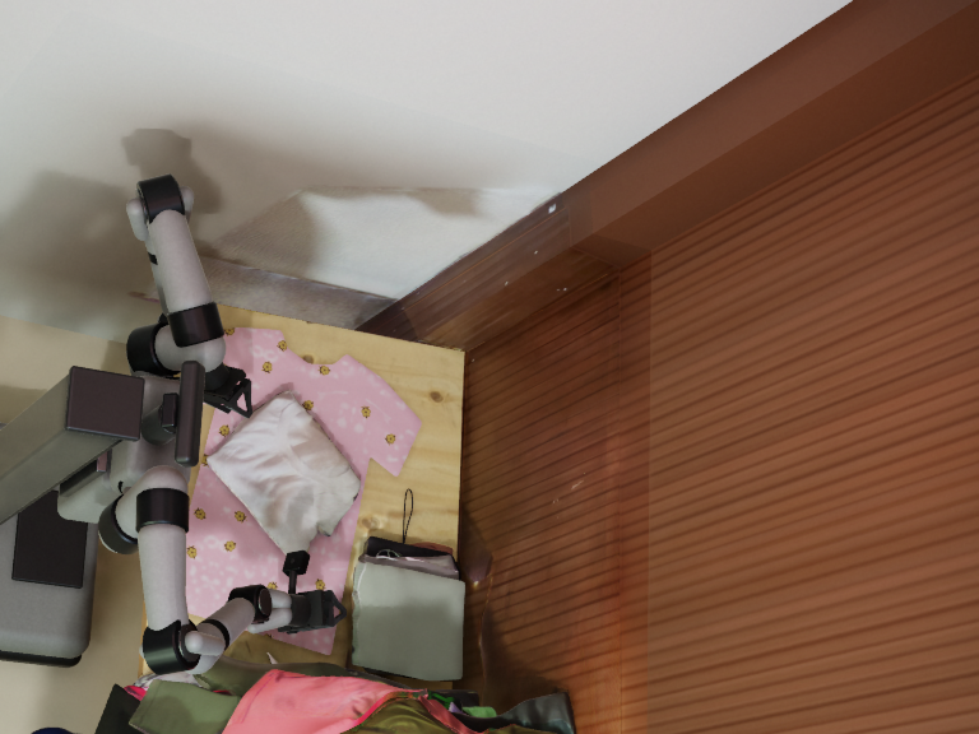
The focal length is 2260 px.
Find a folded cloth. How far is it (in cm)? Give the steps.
Location: (428, 611)
Opposite edges: (405, 676), (409, 569)
Size in the image = √((409 − 405)² + (676 − 569)²) = 107 px
Real size ≈ 20.6 cm
Depth = focal length × real size / size in the image = 2260 × 20.6 / 107 = 435.1 cm
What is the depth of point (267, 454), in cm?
433.4
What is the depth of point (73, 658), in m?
4.752
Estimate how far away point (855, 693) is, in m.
3.313
